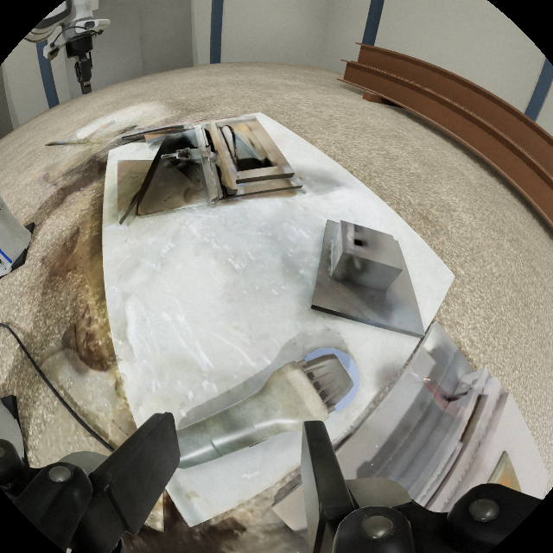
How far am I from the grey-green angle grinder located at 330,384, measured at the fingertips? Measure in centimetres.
20.8 centimetres
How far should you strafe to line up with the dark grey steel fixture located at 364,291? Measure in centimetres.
16.7 centimetres right
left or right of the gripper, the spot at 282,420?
right
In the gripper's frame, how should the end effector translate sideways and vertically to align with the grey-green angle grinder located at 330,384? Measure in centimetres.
7.3 centimetres right and 5.3 centimetres down
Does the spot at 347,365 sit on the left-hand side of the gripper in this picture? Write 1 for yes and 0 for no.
0
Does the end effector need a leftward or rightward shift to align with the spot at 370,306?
right
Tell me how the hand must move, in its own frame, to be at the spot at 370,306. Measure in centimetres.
17.3 centimetres right, 2.8 centimetres up and 32.1 centimetres forward
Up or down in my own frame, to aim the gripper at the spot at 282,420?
down
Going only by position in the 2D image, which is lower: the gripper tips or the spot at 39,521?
the spot at 39,521
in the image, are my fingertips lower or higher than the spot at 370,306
lower
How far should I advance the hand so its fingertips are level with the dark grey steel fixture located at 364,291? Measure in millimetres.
335 millimetres
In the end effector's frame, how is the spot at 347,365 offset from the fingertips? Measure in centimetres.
11.6 centimetres right, 5.5 centimetres down and 26.3 centimetres forward
